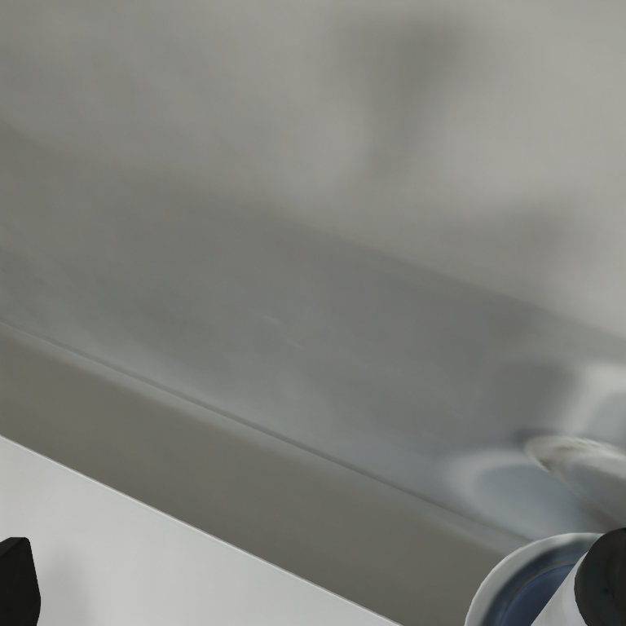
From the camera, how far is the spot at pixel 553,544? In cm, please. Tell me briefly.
The spot at pixel 553,544 appears at a camera distance of 35.7 centimetres.
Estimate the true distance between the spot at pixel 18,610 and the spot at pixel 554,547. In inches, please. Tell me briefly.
Between the spot at pixel 18,610 and the spot at pixel 554,547, the distance is 11.9 inches.
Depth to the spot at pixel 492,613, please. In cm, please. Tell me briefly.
Measured from the camera, the spot at pixel 492,613 is 33.9 centimetres away.
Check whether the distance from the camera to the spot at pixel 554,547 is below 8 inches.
nope
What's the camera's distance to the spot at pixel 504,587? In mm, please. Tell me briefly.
The spot at pixel 504,587 appears at a camera distance of 346 millimetres.
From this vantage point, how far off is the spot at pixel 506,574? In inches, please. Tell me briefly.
The spot at pixel 506,574 is at a depth of 13.7 inches.
